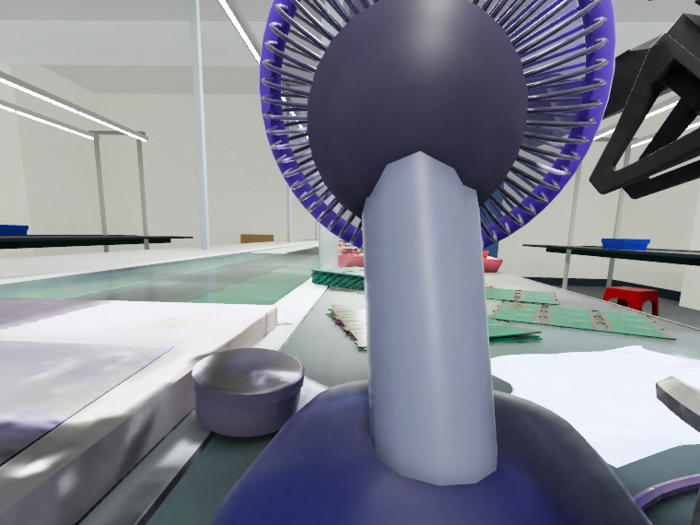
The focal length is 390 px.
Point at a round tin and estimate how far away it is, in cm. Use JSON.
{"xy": [273, 378], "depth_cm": 15.1}
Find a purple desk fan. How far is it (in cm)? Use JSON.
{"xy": [421, 507], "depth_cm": 7.7}
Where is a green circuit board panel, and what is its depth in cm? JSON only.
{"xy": [556, 317], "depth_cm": 39.0}
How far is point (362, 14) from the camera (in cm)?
8.5
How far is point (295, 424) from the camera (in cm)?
12.0
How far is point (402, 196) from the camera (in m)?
0.092
